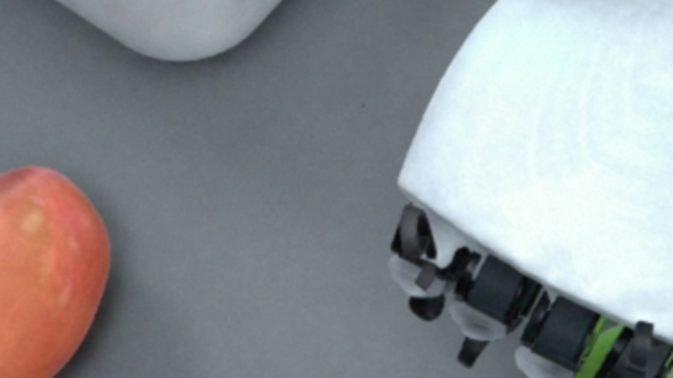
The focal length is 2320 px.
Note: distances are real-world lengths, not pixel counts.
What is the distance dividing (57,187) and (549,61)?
225mm

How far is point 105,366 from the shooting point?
76.5 centimetres

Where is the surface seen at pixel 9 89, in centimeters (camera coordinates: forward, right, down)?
(81.9, -11.5, -3.5)

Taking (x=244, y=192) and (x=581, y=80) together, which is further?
(x=244, y=192)

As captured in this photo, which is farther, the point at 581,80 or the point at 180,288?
the point at 180,288

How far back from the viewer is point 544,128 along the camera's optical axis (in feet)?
1.855

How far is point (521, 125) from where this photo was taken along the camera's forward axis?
1.858 ft

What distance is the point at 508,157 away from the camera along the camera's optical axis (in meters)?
0.565

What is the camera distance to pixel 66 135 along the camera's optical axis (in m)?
0.807

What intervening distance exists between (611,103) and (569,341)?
6.0cm

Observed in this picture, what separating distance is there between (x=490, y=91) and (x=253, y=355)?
0.707ft

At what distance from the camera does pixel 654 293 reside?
1.829 ft

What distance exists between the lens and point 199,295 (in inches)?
30.39

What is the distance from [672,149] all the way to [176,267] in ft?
0.846

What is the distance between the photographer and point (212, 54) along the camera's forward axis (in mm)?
806

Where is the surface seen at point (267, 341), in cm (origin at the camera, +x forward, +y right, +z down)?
(76.1, -2.3, 5.0)

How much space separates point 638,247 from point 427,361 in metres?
0.201

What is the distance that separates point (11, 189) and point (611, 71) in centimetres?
24.3

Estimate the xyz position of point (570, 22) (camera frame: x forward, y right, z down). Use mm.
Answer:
(571, 58, -41)

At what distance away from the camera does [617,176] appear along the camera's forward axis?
1.840 ft
